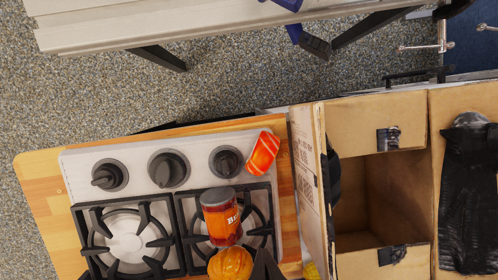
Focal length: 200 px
Input: Looking down the gripper's axis, how far ahead of the tips is the stove knob near <171, 173> (mm)? Leave out the unit.
Output: 146
Input: how far is the stove knob near <171, 173> off the gripper centerline, left or right (mm)? Leave out the unit. Use signs: + is left.
Output: 112
Input: Check the distance from my fingertips to the orange can. Use mm. Leave out the unit.
Output: 130
Input: does the gripper need to shift left to line up with the spot at pixel <313, 52>
Output: No.
